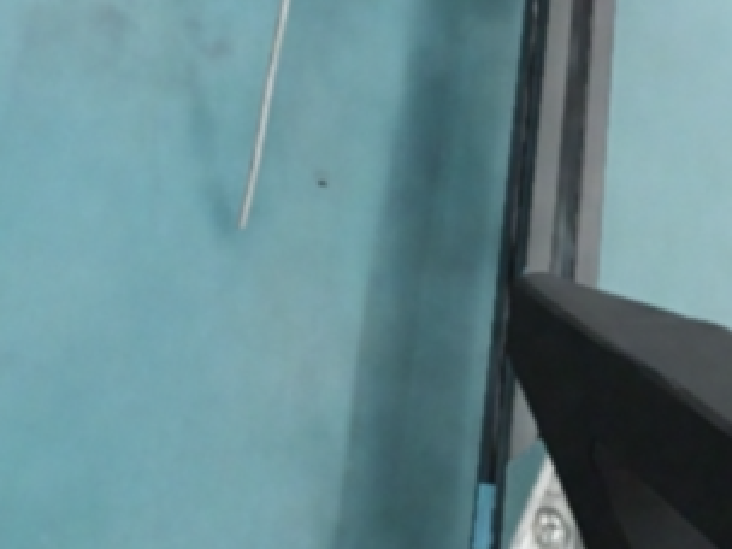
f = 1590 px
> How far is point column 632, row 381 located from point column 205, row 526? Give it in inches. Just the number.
10.2
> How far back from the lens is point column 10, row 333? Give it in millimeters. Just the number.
388
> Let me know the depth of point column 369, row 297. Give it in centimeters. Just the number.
42.6
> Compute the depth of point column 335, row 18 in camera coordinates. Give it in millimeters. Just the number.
461
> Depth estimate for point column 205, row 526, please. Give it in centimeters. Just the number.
38.5
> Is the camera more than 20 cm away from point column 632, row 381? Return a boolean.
false
